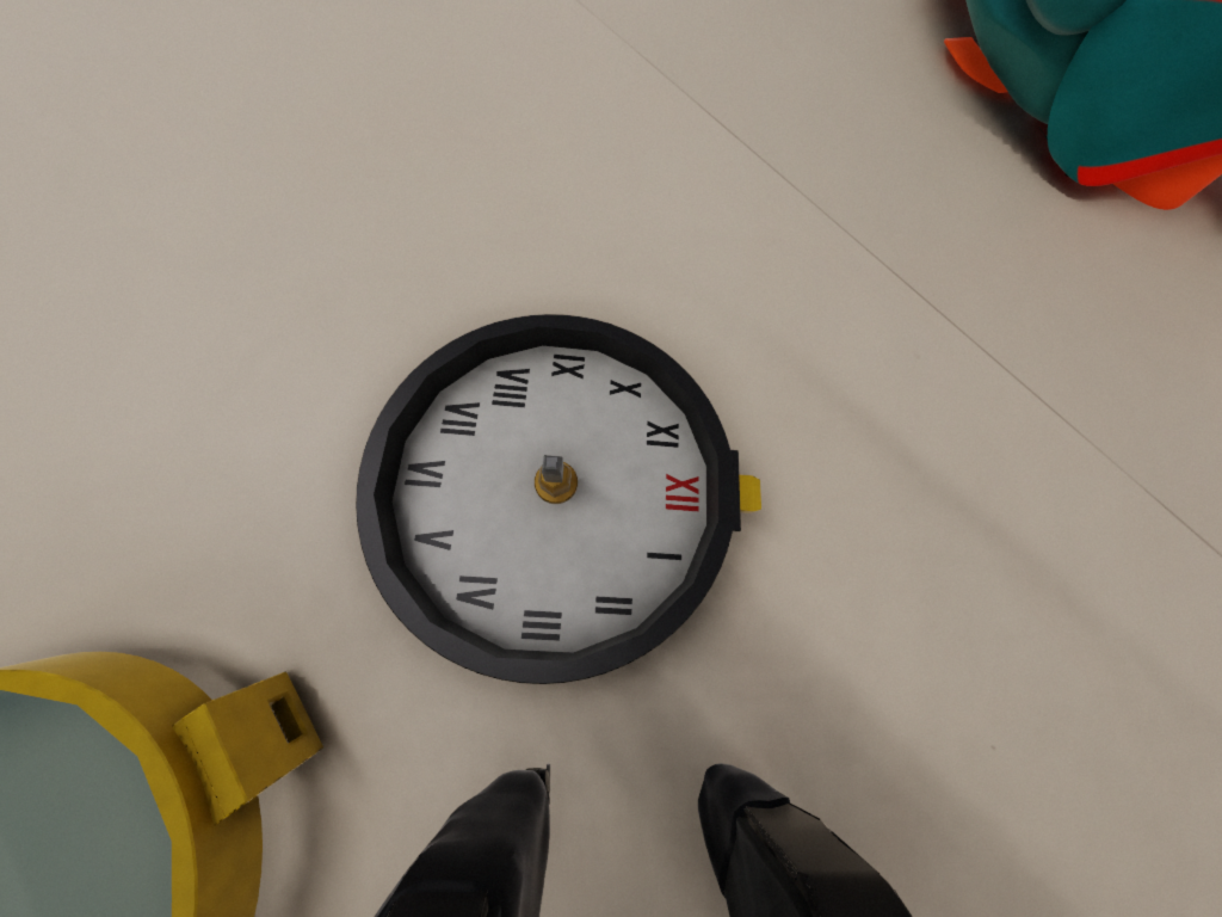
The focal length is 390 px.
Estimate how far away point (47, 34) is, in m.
0.158
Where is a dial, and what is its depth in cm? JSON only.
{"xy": [525, 479], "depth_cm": 10.9}
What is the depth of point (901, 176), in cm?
17.6
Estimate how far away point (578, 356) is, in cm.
12.1
